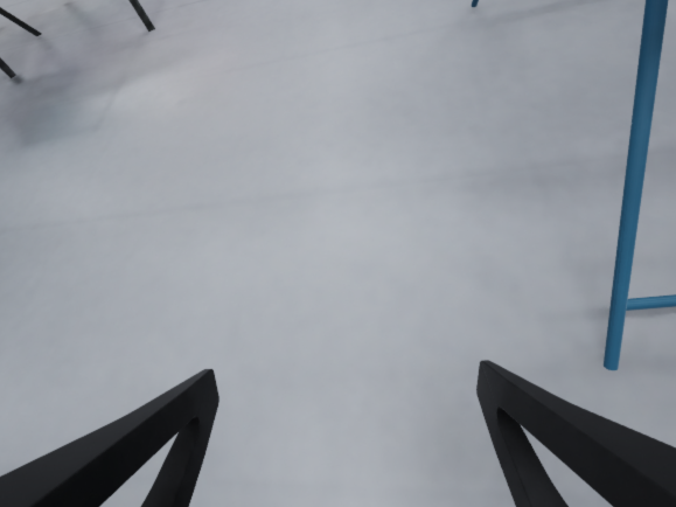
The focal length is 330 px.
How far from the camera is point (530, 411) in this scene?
0.081 metres

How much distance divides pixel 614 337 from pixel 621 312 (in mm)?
30

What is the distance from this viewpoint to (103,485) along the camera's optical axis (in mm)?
65

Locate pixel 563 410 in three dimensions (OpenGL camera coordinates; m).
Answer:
(0.050, -0.035, -0.073)

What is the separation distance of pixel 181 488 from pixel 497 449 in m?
0.091

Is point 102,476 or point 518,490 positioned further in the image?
point 518,490

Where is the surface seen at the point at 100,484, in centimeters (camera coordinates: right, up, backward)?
(-4.5, -4.4, -6.5)

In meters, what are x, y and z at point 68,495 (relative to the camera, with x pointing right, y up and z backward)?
(-0.045, -0.041, -0.058)

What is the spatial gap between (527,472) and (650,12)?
0.331 m

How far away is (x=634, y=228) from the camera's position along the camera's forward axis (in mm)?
290

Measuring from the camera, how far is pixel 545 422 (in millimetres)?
75

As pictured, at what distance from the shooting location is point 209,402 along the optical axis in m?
0.109

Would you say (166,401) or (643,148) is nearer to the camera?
(166,401)

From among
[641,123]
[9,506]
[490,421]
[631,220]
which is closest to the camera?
[9,506]

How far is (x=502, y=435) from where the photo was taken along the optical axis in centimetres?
9.6

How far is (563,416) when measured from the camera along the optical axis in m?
0.070

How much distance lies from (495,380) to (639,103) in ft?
0.975

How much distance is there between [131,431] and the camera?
7.3cm

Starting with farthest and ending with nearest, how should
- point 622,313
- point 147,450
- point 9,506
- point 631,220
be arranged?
point 622,313 > point 631,220 > point 147,450 > point 9,506

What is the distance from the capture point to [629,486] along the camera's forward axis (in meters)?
0.054

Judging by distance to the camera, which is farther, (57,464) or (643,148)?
(643,148)

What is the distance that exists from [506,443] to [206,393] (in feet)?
0.300
